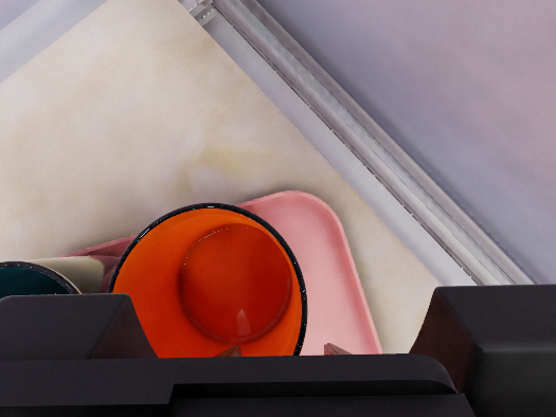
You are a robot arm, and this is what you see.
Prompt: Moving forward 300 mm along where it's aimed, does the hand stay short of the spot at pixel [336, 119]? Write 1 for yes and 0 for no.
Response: 0

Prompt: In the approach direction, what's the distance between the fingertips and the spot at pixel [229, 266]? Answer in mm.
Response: The spot at pixel [229, 266] is 83 mm ahead.

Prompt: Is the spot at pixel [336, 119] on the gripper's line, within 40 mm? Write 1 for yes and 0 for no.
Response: 0

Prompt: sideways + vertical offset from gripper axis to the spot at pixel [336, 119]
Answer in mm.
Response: Shift 50 mm right and 50 mm up.

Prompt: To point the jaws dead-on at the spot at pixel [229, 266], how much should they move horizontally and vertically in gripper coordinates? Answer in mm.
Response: Move 33 mm left and 21 mm down.

